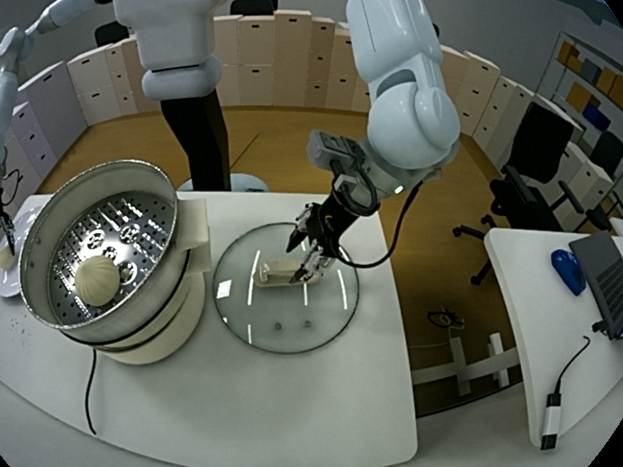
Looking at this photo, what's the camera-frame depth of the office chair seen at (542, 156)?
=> ~1071 millimeters
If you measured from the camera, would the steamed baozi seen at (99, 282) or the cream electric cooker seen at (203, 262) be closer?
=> the steamed baozi
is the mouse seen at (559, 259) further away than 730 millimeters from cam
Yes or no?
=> no
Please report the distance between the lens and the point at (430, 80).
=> ~207 millimeters
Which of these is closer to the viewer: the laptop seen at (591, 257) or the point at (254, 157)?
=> the laptop seen at (591, 257)
